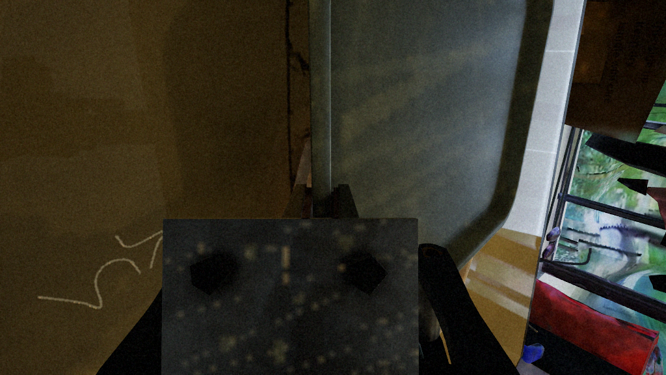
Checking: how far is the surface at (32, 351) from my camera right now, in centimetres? 19.8 cm
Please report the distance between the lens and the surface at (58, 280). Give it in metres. 0.196 m
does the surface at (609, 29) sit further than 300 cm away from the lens No
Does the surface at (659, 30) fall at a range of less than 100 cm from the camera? No
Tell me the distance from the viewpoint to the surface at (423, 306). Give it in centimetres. 10.5 cm
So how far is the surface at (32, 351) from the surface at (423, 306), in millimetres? 209 mm
